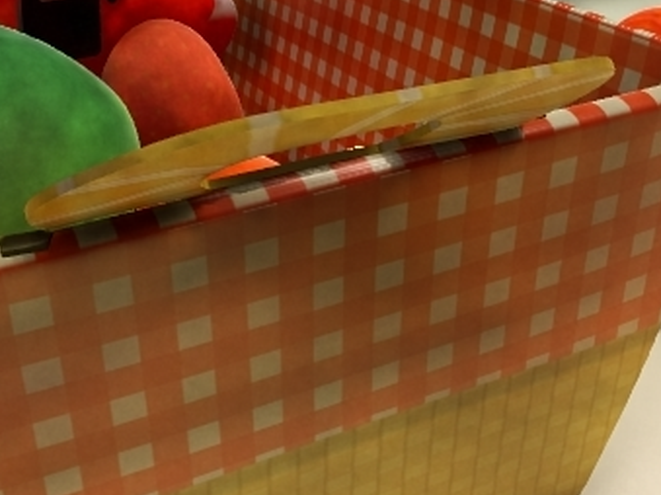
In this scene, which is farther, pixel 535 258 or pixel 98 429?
pixel 535 258

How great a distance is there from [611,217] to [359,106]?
0.09m

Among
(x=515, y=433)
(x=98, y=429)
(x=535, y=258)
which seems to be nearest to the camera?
(x=98, y=429)

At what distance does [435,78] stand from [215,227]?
138 millimetres

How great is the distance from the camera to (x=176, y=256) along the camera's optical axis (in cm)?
14.8

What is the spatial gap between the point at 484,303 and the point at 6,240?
0.265ft

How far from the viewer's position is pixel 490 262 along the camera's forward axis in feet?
0.58

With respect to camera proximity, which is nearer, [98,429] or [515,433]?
[98,429]

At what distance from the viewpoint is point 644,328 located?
20.9cm

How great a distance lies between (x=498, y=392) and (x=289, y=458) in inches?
1.65

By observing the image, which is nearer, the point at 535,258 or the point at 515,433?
the point at 535,258

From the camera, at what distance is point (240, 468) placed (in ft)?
0.59

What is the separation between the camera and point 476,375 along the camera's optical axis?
0.19 meters

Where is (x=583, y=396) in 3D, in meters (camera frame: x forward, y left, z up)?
(0.212, -0.050, -0.029)

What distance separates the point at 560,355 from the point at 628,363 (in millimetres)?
20

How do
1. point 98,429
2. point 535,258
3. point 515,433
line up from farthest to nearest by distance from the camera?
point 515,433 > point 535,258 > point 98,429

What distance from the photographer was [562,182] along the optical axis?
17.4cm

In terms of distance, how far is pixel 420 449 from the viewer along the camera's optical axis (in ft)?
0.65

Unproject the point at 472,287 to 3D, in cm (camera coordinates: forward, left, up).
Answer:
(17.9, -2.4, -0.7)

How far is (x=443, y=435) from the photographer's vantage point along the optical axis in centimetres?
19.9

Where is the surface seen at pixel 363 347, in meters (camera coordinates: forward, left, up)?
(0.176, -0.006, -0.016)

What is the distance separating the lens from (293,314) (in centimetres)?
16.5
